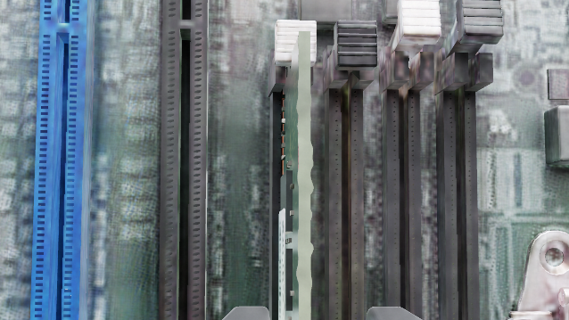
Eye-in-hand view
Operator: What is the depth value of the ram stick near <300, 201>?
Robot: 12.7 centimeters
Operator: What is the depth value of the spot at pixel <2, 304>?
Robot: 15.3 centimeters
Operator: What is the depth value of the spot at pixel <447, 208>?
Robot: 15.7 centimeters
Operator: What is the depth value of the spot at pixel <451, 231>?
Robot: 15.7 centimeters
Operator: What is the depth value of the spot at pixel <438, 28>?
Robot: 14.5 centimeters
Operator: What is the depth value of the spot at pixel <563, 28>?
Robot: 16.8 centimeters
